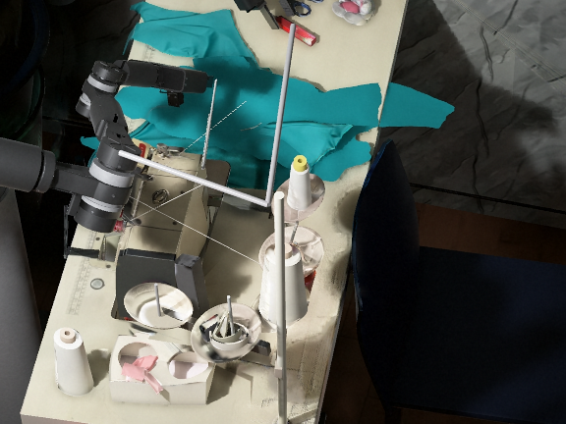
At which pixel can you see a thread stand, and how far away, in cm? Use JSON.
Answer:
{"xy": [162, 297], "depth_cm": 437.5}

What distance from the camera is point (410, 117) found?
496.1 centimetres

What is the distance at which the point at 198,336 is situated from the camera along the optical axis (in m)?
4.316

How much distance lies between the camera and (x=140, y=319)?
4339 millimetres

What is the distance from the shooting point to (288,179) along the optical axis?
458.9cm

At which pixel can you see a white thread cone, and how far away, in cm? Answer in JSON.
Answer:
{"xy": [67, 359], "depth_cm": 443.2}

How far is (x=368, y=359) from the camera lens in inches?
187.26

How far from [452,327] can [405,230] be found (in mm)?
236

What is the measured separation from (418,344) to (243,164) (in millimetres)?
533

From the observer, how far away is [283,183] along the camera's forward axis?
4.585 m

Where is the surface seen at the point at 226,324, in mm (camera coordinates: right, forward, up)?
(-100, 4271, -200)

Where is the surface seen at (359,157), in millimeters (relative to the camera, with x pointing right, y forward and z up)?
(153, 4850, 110)

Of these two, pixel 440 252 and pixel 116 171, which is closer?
pixel 116 171

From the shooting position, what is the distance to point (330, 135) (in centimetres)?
484.7

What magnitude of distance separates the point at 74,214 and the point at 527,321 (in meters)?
1.200

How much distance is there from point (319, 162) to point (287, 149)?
2.76 inches

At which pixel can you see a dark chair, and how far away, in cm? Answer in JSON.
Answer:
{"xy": [522, 349], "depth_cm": 496.6}

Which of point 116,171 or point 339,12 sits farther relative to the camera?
point 339,12

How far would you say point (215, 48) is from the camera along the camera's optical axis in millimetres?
5041

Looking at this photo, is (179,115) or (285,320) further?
(179,115)
